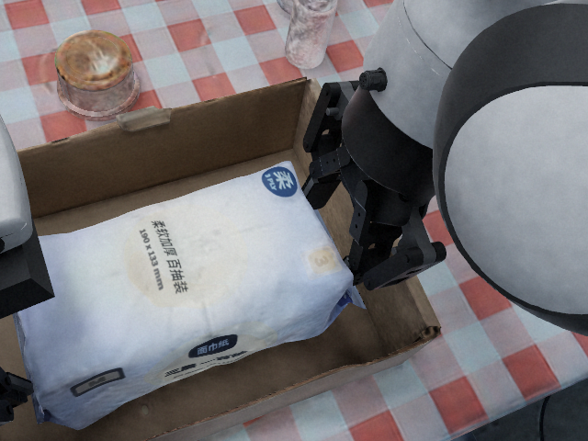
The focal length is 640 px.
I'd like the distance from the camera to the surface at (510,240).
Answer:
The surface at (510,240) appears at a camera distance of 17.5 cm.
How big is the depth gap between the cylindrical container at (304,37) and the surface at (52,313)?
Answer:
Seen from the camera, the cylindrical container at (304,37) lies further off than the surface at (52,313) by about 30.2 cm.
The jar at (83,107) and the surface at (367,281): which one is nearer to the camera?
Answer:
In this photo, of the jar at (83,107) and the surface at (367,281), the one closer to the camera is the surface at (367,281).
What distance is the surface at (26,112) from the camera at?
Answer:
The camera is separated from the surface at (26,112) by 65.7 cm.
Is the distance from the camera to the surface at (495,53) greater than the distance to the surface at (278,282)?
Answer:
no
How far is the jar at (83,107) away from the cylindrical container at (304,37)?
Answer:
The segment joining the jar at (83,107) and the cylindrical container at (304,37) has a length of 24.3 cm.
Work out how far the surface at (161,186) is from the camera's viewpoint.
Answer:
The estimated depth of the surface at (161,186) from the camera is 63.6 cm.
